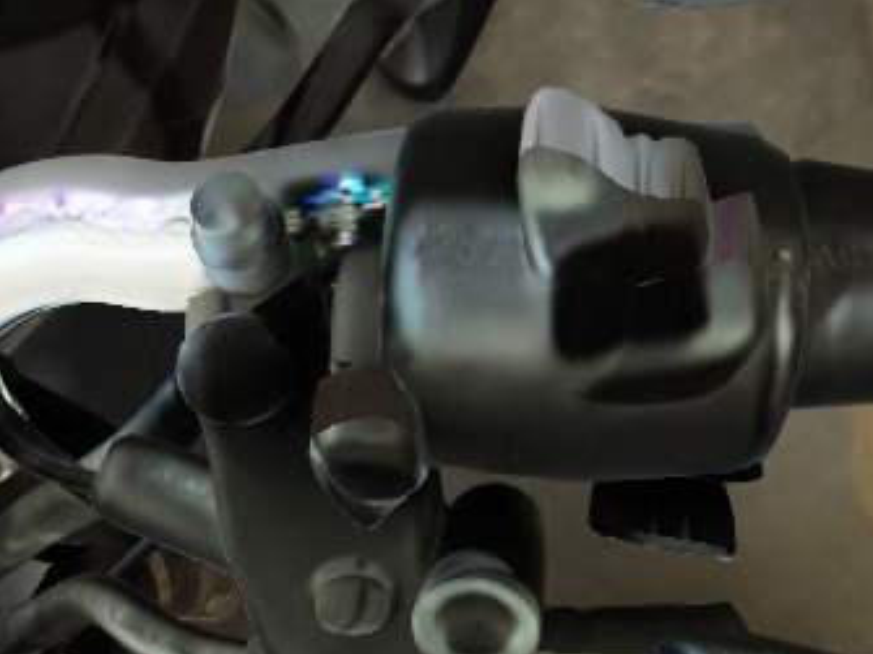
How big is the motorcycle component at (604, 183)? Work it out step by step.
True size ~ 2.3 cm
Edge pixels: (519, 189), (705, 178)
Size in pixels = sqrt((705 - 519)**2 + (189 - 178)**2) = 186 px
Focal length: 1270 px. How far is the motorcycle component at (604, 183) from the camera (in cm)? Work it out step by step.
Depth = focal length * true size / size in pixels = 1270 * 2.3 / 186 = 15.7 cm
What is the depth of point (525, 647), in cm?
18.4
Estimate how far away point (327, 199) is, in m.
0.18
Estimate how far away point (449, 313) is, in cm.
16.4
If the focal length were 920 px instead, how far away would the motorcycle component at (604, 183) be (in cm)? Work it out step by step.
Depth = focal length * true size / size in pixels = 920 * 2.3 / 186 = 11.4 cm
